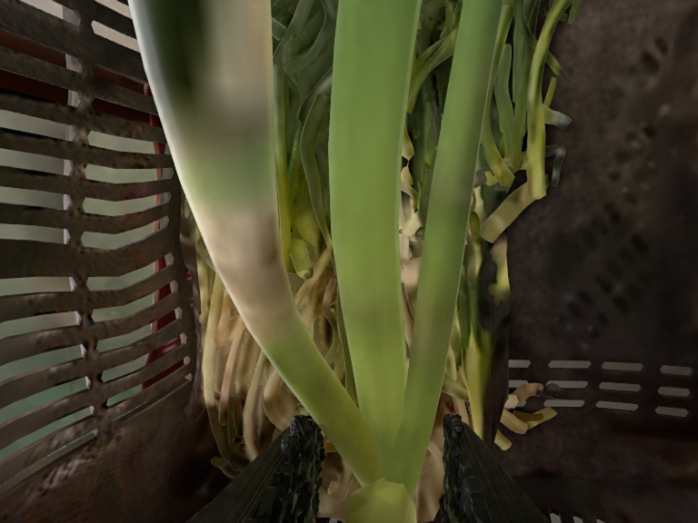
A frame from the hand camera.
By my estimate, point (319,110) is 26.4 cm from the camera.
The distance from the camera to point (681,161) is 29.9 cm.
The camera sees point (673,107) at a depth of 29.7 cm.
The distance from the camera to point (141,69) is 26.3 cm.
